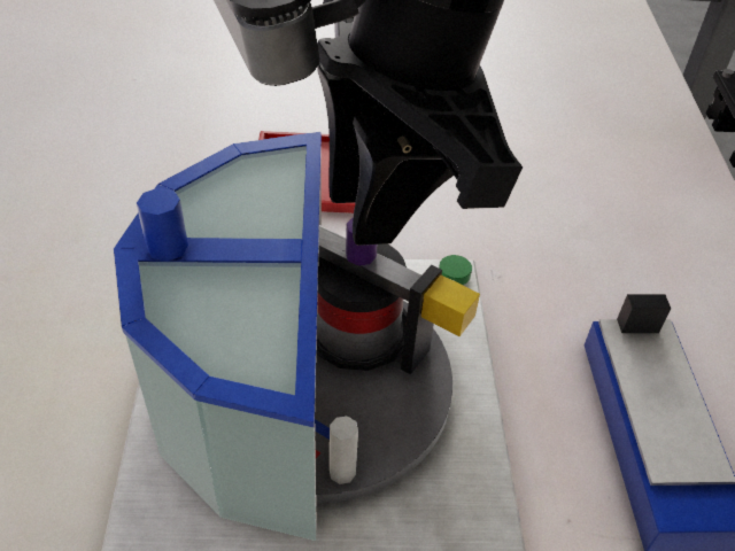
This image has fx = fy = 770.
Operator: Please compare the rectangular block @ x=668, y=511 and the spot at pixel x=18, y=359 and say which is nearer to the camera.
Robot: rectangular block @ x=668, y=511
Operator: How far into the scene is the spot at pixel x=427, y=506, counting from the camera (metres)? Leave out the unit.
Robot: 0.399
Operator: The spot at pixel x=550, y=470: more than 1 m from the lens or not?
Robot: no
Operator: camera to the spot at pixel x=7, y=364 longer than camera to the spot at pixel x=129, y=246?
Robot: yes
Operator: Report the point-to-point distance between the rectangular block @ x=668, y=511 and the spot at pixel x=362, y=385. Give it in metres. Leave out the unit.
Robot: 0.174
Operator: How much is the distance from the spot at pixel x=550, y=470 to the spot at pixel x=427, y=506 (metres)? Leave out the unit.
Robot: 0.086
